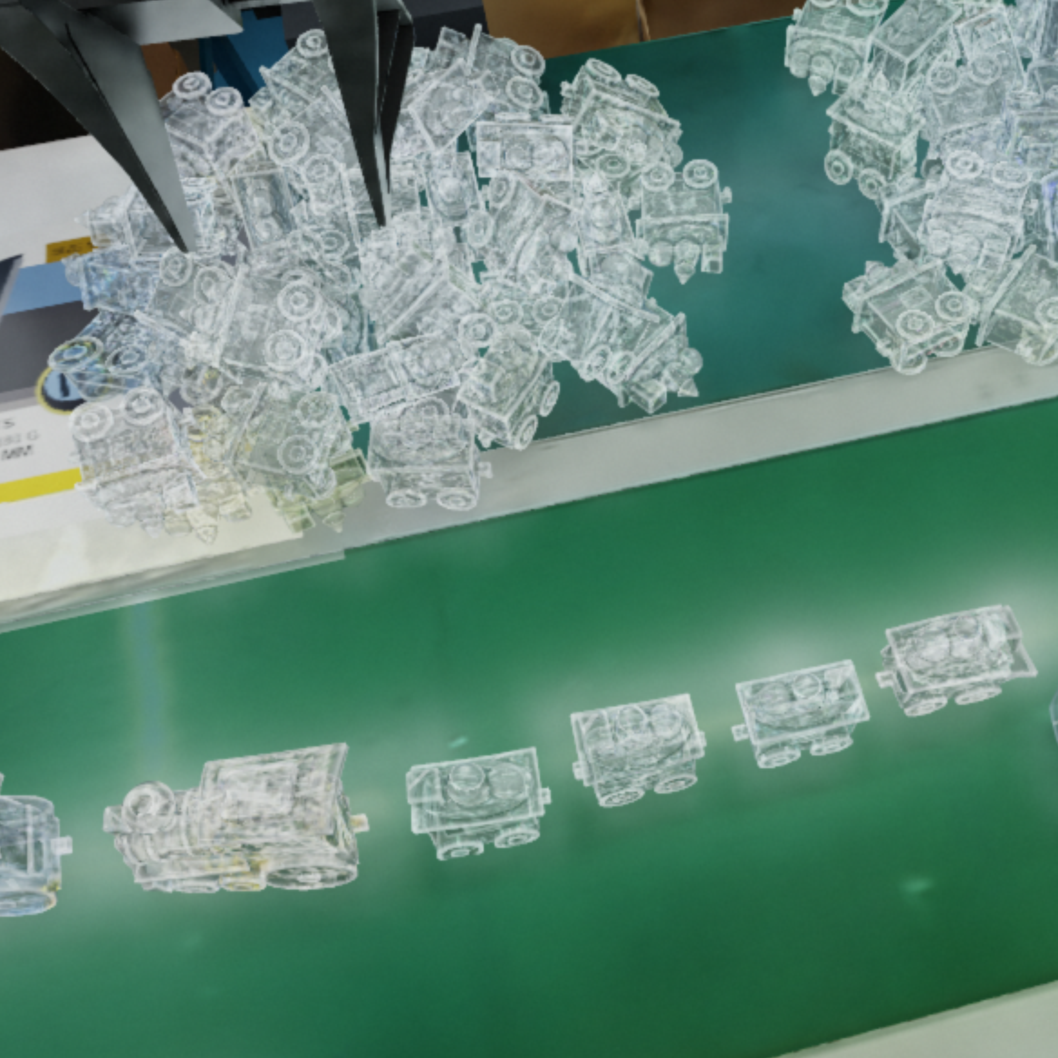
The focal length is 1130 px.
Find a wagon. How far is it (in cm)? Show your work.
Position in the image: (879, 142)
Edges: (832, 105), (914, 174)
Apparent span = sqrt((914 - 832)**2 + (174 - 105)**2) = 107 px
Real span ~ 6.6 cm
Depth = focal length * real span / apparent span = 1130 * 6.6 / 107 = 69.7 cm
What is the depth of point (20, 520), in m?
0.619
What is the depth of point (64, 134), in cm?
92.9
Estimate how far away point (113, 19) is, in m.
0.403
